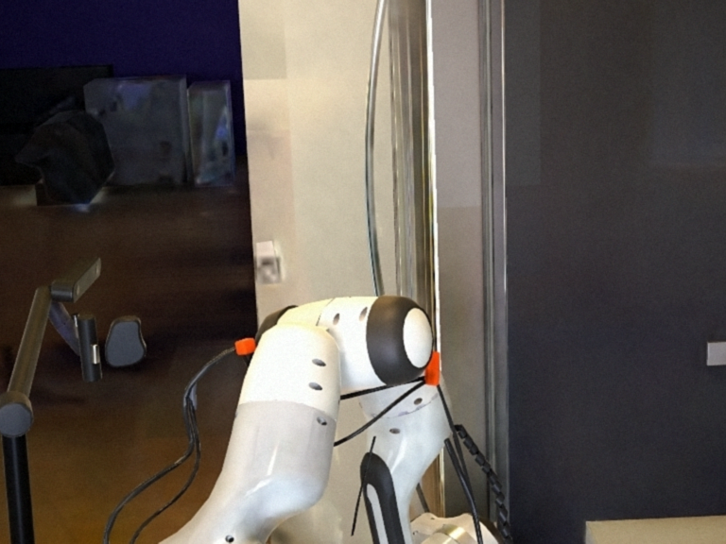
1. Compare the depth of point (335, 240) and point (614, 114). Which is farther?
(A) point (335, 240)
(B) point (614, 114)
A
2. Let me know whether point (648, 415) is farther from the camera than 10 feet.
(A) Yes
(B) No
B
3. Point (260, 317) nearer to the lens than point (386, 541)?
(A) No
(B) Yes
A
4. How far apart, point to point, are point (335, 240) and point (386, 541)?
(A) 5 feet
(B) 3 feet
A
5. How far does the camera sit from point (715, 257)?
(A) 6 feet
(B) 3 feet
A
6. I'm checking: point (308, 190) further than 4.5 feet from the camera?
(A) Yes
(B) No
A
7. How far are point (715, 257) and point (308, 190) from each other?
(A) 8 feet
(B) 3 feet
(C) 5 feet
C
